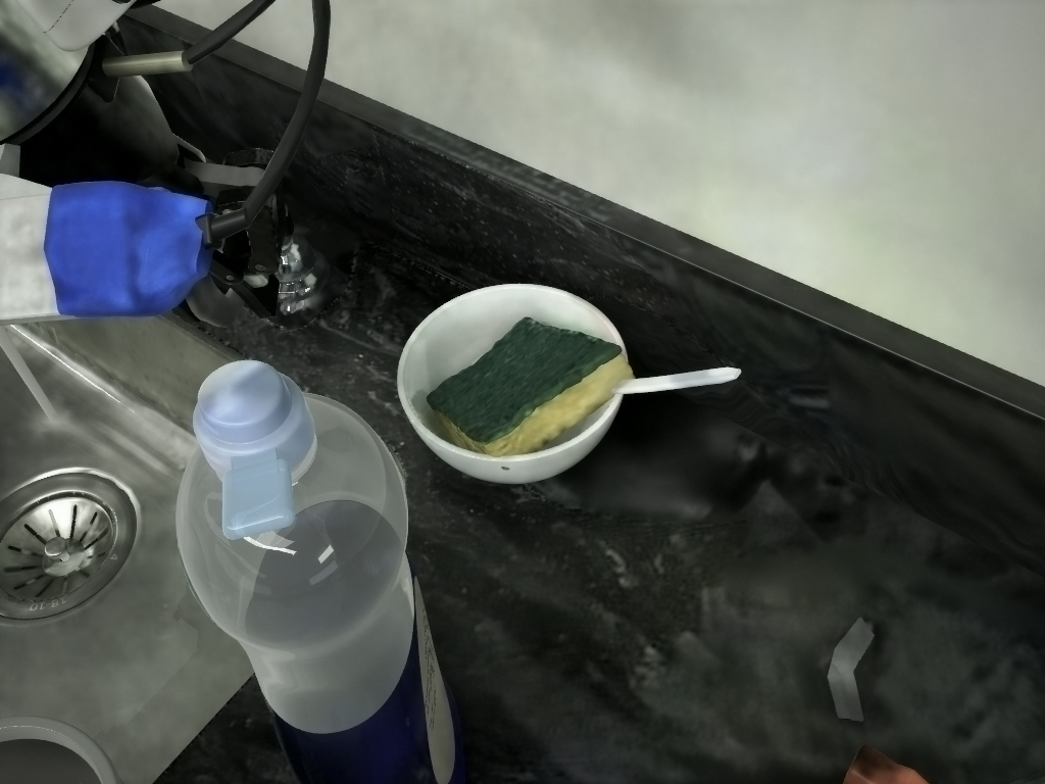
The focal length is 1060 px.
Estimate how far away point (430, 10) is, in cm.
52.7
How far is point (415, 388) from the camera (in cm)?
55.9
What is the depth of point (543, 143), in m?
0.542
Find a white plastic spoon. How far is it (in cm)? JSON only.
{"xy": [639, 383], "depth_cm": 51.6}
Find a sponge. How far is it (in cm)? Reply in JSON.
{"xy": [508, 387], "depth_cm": 53.3}
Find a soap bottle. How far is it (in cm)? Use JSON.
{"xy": [264, 489], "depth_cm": 24.1}
